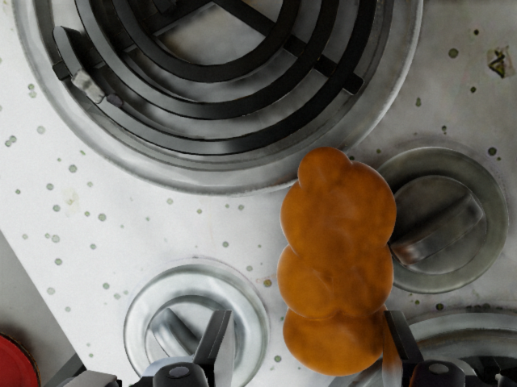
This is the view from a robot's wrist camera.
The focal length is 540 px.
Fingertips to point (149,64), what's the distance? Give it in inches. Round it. roughly 4 inches
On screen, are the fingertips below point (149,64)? Yes.
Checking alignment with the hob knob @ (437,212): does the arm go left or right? Confirmed: right.
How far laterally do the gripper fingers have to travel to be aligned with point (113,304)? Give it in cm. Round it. Estimate: 7 centimetres left.
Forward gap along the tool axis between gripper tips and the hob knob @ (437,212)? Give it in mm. Approximately 12 millimetres.
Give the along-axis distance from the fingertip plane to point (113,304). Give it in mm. Approx. 26 millimetres.
